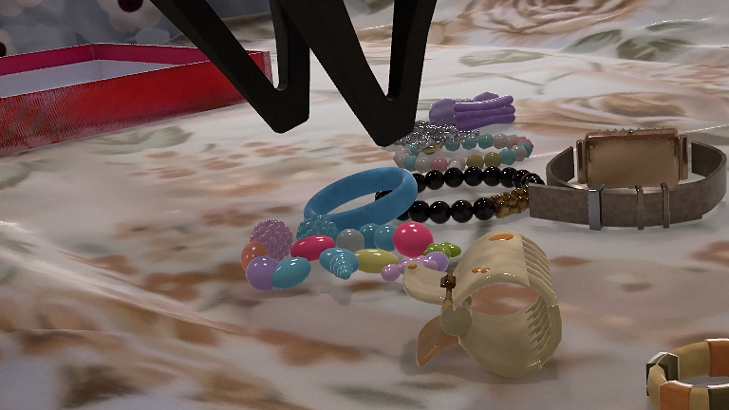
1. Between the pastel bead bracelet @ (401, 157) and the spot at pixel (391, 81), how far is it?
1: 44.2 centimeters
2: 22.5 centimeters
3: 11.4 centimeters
3
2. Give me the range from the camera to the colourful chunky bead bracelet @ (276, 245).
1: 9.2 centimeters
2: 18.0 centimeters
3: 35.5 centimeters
3
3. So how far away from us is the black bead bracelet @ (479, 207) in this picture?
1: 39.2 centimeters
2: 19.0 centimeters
1
